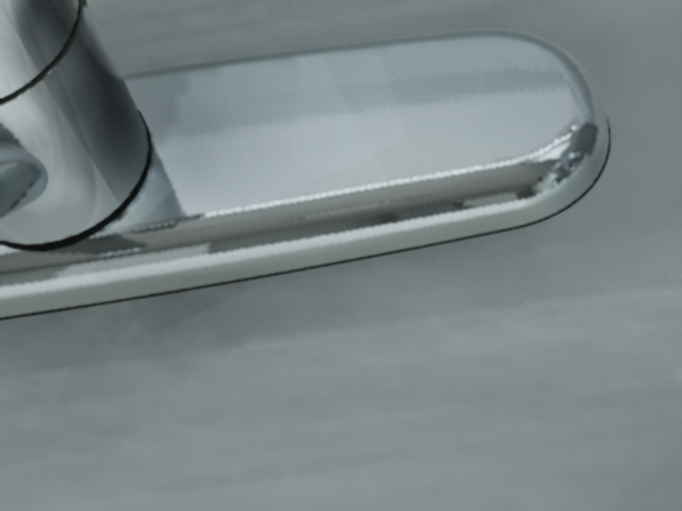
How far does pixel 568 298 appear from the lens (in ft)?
0.662

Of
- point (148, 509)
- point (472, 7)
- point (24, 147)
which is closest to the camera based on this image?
point (24, 147)

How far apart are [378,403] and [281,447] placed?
0.024 metres

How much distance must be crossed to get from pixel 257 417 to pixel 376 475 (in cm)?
3.3

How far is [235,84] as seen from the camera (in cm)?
22.4

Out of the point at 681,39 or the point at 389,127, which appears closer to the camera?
the point at 389,127

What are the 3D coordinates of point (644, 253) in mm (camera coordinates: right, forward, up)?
(65, 205, 0)

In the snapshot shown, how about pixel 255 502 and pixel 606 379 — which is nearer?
pixel 606 379

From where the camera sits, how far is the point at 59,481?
21.0 cm

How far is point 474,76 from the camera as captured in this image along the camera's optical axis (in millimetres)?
219

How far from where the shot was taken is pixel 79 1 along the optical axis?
0.180 m

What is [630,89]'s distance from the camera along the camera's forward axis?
9.01 inches

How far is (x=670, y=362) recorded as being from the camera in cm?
19.9

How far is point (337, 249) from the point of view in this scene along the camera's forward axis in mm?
210

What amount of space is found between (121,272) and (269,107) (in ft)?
0.165

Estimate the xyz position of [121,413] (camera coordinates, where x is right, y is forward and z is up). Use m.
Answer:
(-0.047, 0.205, -0.034)

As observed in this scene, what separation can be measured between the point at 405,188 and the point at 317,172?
2.0cm
